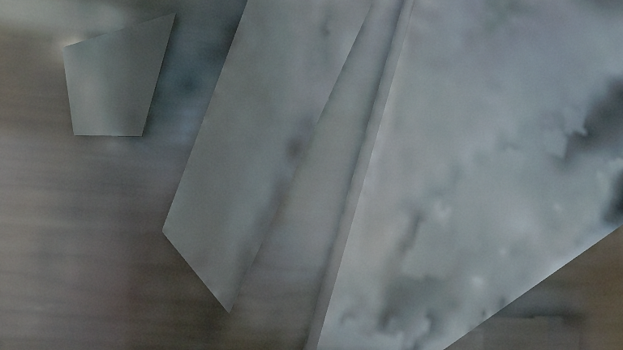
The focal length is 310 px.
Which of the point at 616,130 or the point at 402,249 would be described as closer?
the point at 402,249

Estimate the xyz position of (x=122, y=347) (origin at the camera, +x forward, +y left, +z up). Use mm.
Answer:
(170, 104, -95)

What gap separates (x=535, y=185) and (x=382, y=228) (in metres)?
0.107

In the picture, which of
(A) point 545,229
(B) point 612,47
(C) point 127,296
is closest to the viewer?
(C) point 127,296

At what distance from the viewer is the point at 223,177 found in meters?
0.184

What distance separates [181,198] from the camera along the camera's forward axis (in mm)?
178

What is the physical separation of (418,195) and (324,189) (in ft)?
0.189

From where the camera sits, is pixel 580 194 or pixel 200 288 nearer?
pixel 200 288

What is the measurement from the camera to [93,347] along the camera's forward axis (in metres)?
0.167

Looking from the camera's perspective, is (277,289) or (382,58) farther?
(382,58)

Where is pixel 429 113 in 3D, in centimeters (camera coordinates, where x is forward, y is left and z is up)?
(18.8, -7.2, 3.8)

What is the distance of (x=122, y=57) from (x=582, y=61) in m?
0.299

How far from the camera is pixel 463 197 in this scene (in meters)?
0.187

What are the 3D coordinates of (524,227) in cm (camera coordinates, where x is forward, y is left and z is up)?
(19.3, -13.3, -3.3)

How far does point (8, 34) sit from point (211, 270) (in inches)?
6.87

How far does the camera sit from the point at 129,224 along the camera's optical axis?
176 mm

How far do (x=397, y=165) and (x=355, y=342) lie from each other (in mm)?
101

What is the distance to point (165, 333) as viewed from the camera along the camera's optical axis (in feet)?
0.571

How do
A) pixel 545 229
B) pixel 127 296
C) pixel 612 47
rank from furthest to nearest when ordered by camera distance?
pixel 612 47
pixel 545 229
pixel 127 296

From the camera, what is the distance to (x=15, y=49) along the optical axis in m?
0.173

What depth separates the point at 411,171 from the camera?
18.2 cm

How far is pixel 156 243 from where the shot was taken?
177mm

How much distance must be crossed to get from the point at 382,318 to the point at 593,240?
15.2 centimetres
